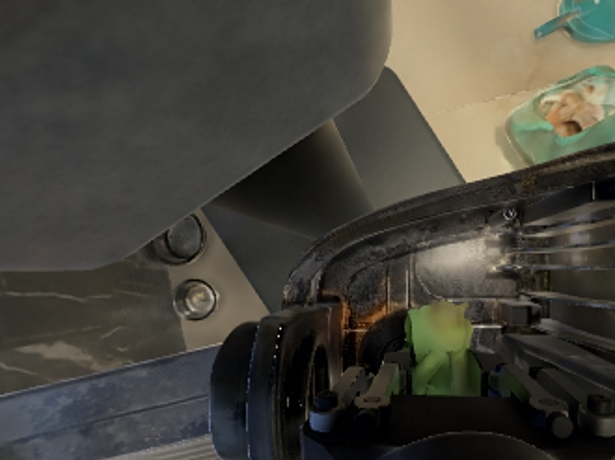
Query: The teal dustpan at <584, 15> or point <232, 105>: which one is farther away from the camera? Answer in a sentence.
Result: The teal dustpan at <584, 15> is the farther one.
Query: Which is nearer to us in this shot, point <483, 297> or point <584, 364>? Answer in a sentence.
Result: That's point <584, 364>.
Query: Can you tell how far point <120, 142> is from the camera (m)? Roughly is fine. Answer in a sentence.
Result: It's 0.14 meters away.
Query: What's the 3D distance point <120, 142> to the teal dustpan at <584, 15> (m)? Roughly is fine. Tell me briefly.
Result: Around 1.50 meters.
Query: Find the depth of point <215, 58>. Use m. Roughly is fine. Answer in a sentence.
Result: I'd say 0.13 meters.
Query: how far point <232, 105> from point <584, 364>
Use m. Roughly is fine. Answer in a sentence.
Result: It comes to 0.20 meters.
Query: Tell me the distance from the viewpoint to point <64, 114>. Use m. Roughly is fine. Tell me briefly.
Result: Estimated at 0.12 meters.
